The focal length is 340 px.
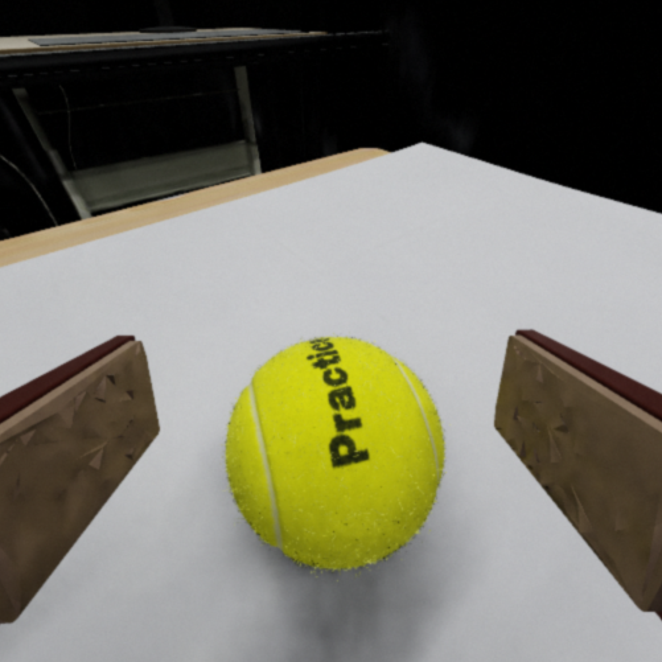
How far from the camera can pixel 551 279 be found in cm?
22.8

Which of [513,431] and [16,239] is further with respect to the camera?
[16,239]

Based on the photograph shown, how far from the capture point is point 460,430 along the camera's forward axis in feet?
0.485

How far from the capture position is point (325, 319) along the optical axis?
20.1 cm

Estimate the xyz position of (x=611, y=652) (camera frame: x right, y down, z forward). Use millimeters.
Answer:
(80, 91, 97)

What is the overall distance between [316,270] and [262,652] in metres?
0.196

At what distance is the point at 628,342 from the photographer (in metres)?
0.185

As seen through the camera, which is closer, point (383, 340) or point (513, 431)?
point (513, 431)

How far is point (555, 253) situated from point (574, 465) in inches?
9.88

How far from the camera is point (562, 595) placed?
4.18 inches

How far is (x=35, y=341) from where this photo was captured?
0.188 m

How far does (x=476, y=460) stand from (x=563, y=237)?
0.723 feet

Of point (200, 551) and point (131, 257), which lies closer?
point (200, 551)

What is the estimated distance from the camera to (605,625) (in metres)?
0.101

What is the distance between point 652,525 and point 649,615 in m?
0.107

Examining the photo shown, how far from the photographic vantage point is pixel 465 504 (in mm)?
126

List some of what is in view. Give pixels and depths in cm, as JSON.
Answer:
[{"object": "yellow tennis ball", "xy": [354, 430], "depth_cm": 7.6}]

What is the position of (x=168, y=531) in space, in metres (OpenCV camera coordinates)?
(-0.057, 0.071, 0.120)
